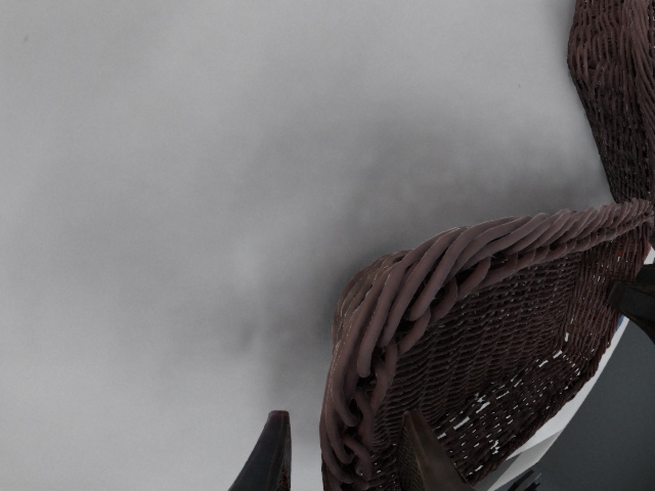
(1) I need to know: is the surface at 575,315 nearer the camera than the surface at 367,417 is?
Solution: No.
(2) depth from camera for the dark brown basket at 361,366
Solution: 6.6 cm.
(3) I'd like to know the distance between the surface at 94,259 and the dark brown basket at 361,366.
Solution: 9.4 cm.
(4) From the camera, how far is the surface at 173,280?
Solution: 10.8 cm.
